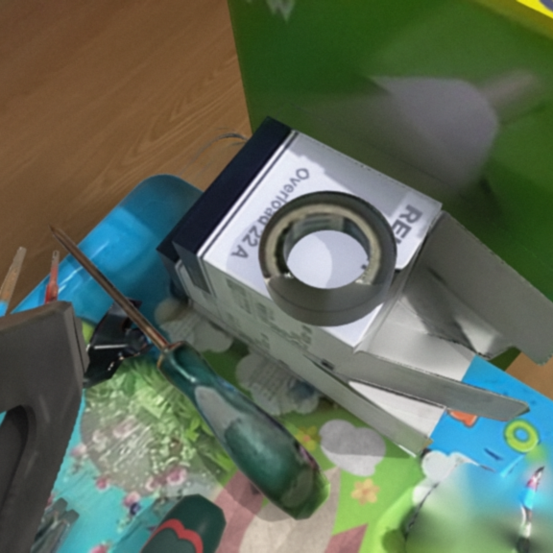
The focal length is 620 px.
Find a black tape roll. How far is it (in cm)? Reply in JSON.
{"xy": [303, 222], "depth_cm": 25.1}
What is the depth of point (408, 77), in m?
0.28
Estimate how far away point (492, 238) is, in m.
0.33
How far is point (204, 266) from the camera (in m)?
0.27
